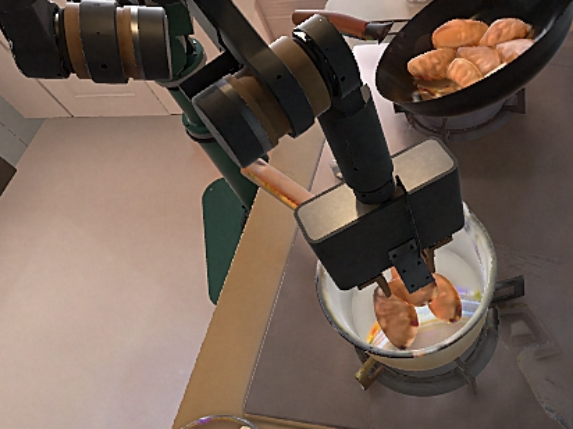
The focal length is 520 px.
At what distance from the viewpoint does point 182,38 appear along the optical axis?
3.551 feet

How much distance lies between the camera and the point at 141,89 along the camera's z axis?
232.1 cm

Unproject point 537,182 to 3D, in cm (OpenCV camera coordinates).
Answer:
(35.6, -4.6, 70.2)

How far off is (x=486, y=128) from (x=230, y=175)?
74.0cm

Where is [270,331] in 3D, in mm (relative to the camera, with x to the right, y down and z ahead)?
(-21, 163, 724)

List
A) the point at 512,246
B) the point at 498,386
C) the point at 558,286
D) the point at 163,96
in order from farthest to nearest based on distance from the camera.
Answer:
1. the point at 163,96
2. the point at 512,246
3. the point at 558,286
4. the point at 498,386

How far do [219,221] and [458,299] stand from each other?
1.203m

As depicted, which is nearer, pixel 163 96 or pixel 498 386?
pixel 498 386

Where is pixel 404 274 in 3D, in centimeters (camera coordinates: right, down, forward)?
(10.9, 5.6, 47.0)

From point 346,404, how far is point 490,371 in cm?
18.0

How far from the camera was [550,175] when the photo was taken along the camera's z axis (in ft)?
2.301

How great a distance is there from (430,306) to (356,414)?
164 millimetres

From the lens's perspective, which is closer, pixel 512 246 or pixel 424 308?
pixel 424 308

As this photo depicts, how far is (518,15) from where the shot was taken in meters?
0.772

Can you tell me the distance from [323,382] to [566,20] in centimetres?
53.6

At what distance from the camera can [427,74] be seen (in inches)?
31.95

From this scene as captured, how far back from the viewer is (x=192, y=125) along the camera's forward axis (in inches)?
49.91

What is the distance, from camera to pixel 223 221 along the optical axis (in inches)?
66.68

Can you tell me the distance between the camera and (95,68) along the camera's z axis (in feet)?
2.187

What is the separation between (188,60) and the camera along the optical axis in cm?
114.7

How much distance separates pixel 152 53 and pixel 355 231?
1.224ft

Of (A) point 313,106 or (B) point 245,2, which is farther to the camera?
(B) point 245,2

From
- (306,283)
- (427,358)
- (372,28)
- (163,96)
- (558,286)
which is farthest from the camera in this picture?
(163,96)
